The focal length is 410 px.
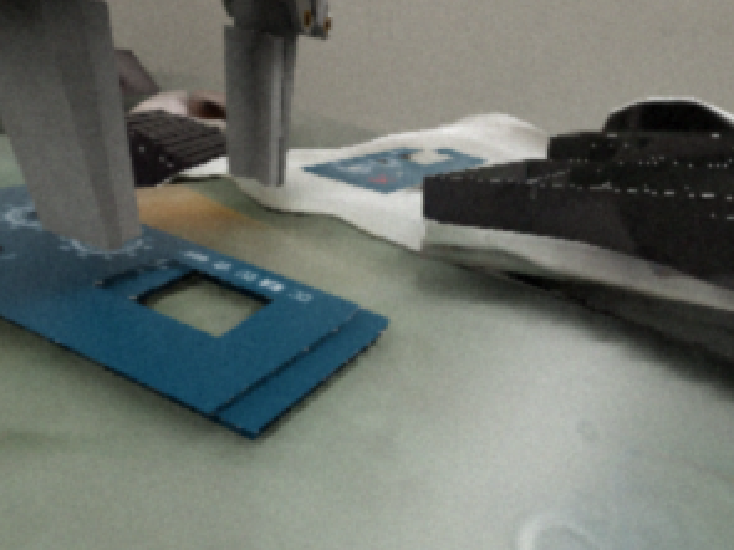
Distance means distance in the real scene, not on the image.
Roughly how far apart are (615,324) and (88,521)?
0.612 feet

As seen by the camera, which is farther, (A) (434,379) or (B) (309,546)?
(A) (434,379)

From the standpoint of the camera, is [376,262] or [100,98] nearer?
[100,98]

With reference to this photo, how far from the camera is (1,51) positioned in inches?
3.91

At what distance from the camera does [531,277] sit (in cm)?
16.0

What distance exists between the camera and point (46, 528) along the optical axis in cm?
6.6

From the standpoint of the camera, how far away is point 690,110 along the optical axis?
44.7cm

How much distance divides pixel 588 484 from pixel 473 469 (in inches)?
1.14

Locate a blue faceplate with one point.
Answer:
(110, 329)

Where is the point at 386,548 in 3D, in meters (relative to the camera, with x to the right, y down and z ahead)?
(0.004, 0.052, 0.069)

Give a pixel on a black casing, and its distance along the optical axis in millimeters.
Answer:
[573,217], 146 millimeters

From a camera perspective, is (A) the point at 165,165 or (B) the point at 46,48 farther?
(A) the point at 165,165

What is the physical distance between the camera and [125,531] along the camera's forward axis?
0.067 metres

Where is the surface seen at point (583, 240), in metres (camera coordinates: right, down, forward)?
(0.079, -0.011, 0.145)

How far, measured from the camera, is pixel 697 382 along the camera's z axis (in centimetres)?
13.7

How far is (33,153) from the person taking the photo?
0.362ft

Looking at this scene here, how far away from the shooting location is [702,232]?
12.4 cm

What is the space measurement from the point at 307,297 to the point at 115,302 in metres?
0.053

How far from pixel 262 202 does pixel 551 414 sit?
0.160m
